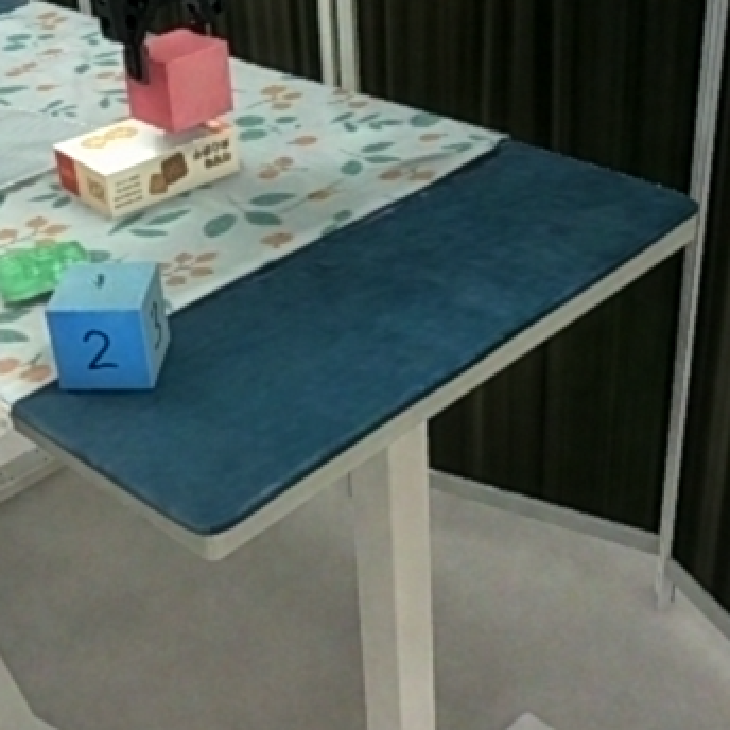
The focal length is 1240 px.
Prompt: What's the distance to the blue cube block at 98,308 from the camera position? In cm, please.
Response: 85.1

Prompt: Which one's further back, point 90,136 or the green flat packet at 18,281?
Response: point 90,136

Prompt: Distance between the blue cube block at 98,308 and the green flat packet at 18,281 please
In cm, please.
Response: 19.7

Prompt: Is the pink red cube block at 179,68 in excess of 80 centimeters from the lens?
Response: yep

Prompt: What's the depth of point 389,332 in this frame? In cm, please.
Response: 93.8

Prompt: Find the distance between point 442,397 and the camera. In cm, please.
Response: 90.4

Prompt: Which of these is closer to the viewer: point 342,433 or point 73,28?
Response: point 342,433

Prompt: Depth to point 329,141, please. In cm, please.
Response: 124.8

